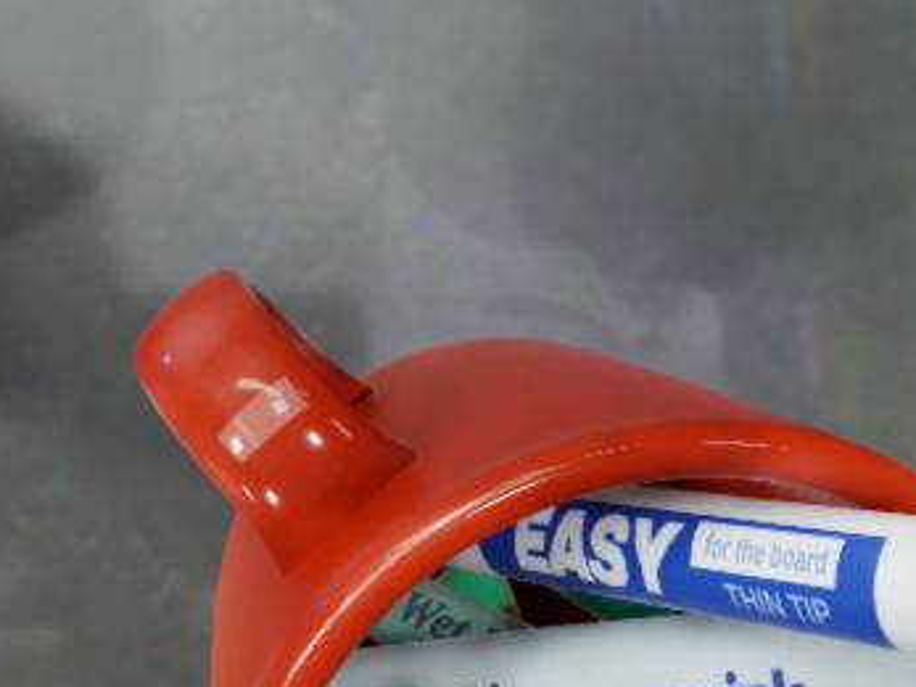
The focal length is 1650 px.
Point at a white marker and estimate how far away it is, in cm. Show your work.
Pixel: (753, 564)
Edges: (838, 639), (859, 510)
Apparent size = sqrt((859 - 838)^2 + (639 - 510)^2) = 131 px
Physical size ≈ 1.2 cm
Distance from the camera = focal length * physical size / apparent size = 1650 * 1.2 / 131 = 15.1 cm
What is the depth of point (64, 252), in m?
0.39
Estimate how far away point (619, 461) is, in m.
0.15
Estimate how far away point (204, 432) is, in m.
0.17
